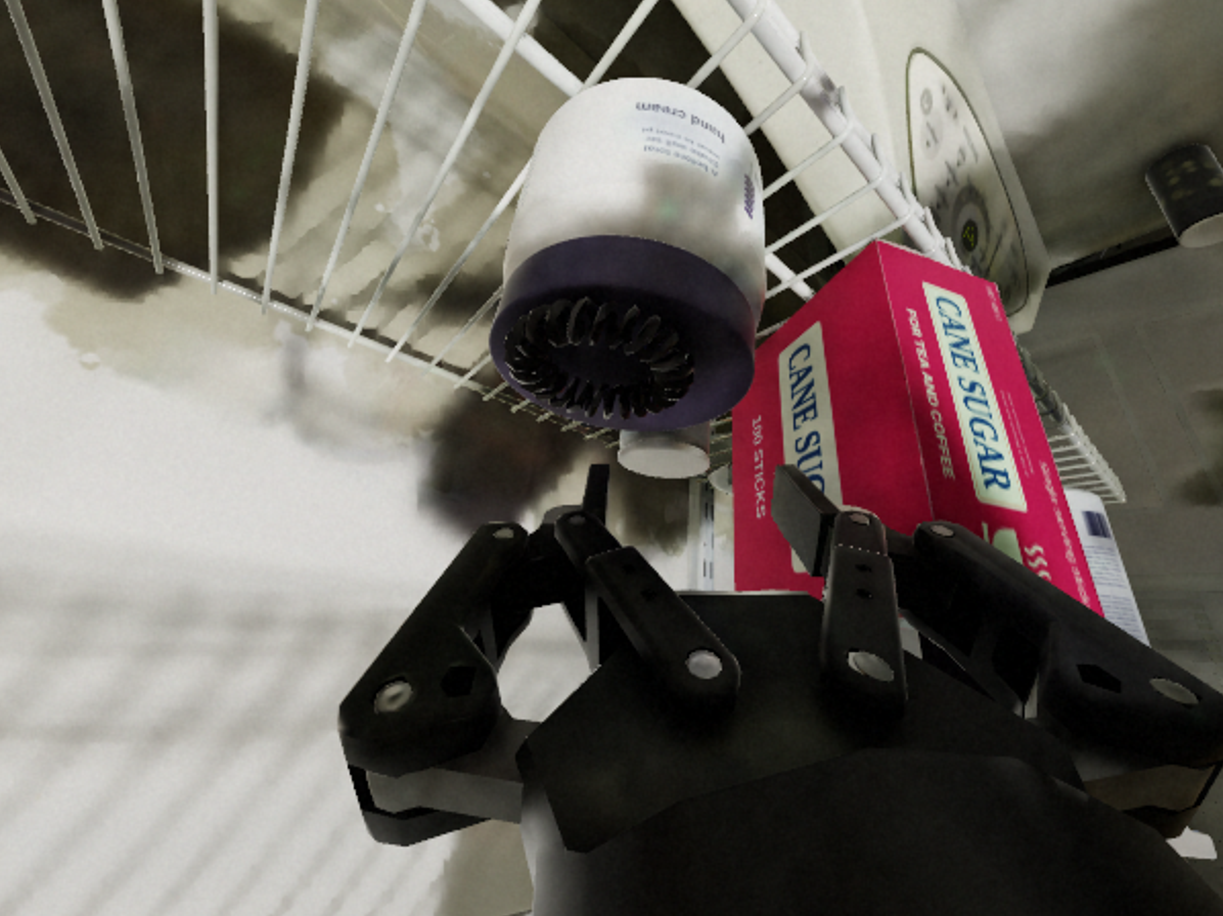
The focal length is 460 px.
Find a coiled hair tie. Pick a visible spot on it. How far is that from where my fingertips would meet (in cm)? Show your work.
Where the fingertips would meet: pixel (693, 483), depth ~ 17.4 cm
Coiled hair tie: pixel (667, 389), depth ~ 13.0 cm
Forward = object depth - fingertip depth = 13.0 - 17.4 = -4.4 cm
Right of the fingertips ~ -1.2 cm
Down from the fingertips ~ -3.1 cm
Straight-line distance = sqrt(forward**2 + right**2 + down**2) = sqrt((-4.4)**2 + (-1.2)**2 + (-3.1)**2) = 5.5 cm
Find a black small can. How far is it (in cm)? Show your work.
Pixel: (1201, 182)
Edge pixels: (1173, 151), (1221, 241)
Span in pixels = sqrt((1221 - 1173)**2 + (241 - 151)**2) = 102 px
Physical span ~ 9.5 cm
Distance from the camera = focal length * physical span / span in pixels = 460 * 9.5 / 102 = 42.8 cm
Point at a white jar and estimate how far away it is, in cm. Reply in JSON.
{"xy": [698, 203], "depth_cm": 12.7}
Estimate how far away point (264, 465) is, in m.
0.295
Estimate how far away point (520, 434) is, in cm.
42.1
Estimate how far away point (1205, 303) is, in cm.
125.9
